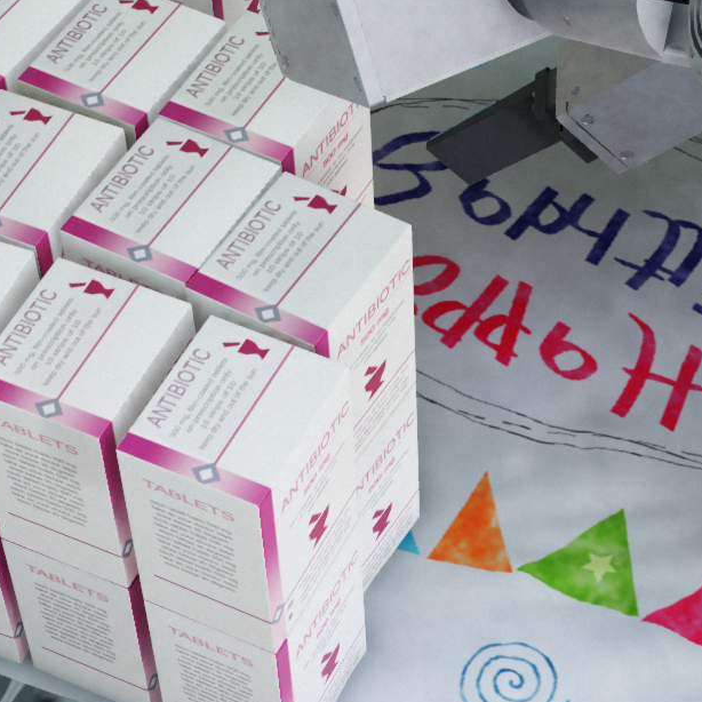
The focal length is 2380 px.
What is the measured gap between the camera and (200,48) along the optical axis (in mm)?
959

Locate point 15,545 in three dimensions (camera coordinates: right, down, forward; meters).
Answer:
(-0.130, 0.076, 0.923)

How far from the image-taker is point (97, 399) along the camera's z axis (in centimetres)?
84.5

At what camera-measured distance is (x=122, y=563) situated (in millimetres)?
894

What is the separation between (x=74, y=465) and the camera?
0.86 m

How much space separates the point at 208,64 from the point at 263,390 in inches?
6.70

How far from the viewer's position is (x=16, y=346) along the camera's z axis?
862 millimetres

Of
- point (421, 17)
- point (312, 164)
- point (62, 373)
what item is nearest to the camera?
point (421, 17)

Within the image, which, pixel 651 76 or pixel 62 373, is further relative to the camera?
pixel 651 76

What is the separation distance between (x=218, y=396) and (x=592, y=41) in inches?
7.50

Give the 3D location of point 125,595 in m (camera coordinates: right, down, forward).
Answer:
(-0.086, 0.093, 0.911)

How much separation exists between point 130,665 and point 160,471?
0.503ft

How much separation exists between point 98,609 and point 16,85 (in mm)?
215

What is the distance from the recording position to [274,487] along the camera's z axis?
821mm

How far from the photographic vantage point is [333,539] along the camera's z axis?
0.90 m

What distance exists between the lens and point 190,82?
0.95m

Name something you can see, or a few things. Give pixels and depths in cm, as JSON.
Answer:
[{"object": "box", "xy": [247, 476], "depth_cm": 82.1}]
